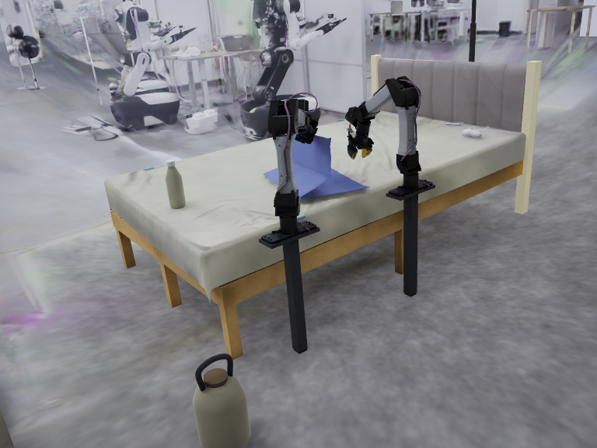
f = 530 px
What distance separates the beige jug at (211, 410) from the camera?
Roughly 1.53 m.

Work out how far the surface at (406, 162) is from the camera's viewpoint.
Roughly 2.13 m.

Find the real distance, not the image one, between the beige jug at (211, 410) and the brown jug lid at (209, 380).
Roughly 0.08 m.

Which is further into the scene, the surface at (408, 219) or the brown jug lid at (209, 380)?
The surface at (408, 219).

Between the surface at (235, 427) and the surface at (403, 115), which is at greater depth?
The surface at (403, 115).

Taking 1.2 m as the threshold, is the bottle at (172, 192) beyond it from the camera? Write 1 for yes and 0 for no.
1

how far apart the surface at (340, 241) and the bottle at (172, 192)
Roughly 0.72 m.

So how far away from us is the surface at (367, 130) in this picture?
Roughly 2.33 m.

